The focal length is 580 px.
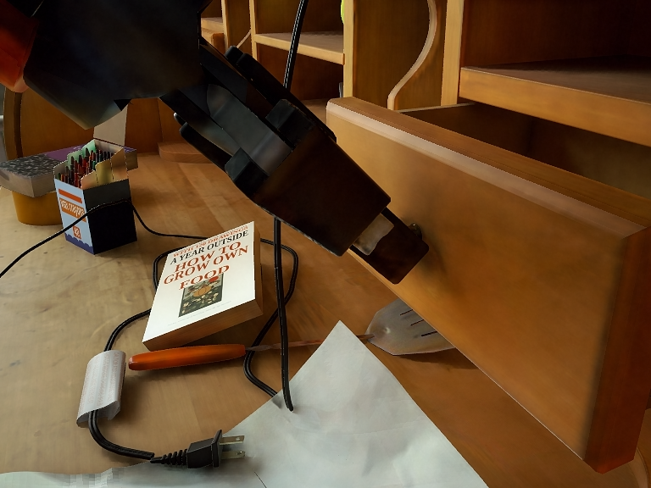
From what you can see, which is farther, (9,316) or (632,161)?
(9,316)

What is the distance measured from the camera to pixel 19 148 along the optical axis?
1062 mm

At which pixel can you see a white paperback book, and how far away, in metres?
(222, 288), 0.531 metres

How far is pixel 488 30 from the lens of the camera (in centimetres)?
34.3

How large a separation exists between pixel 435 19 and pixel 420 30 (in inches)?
2.95

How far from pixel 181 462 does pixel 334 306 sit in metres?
0.237

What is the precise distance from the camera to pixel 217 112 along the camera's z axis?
168 millimetres

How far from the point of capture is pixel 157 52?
0.520 ft

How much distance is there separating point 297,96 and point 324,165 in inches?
24.13

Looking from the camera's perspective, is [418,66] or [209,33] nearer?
[418,66]

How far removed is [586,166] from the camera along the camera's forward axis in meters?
0.337

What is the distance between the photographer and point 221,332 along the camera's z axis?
0.539m

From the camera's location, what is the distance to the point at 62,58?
0.159 m

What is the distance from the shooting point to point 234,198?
2.908 ft

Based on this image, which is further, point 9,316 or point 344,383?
point 9,316

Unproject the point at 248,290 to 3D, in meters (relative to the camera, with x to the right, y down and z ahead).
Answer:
(-0.067, 0.041, 0.509)

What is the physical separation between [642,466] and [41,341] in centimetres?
49.1

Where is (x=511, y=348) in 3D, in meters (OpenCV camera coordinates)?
(0.066, 0.037, 0.206)
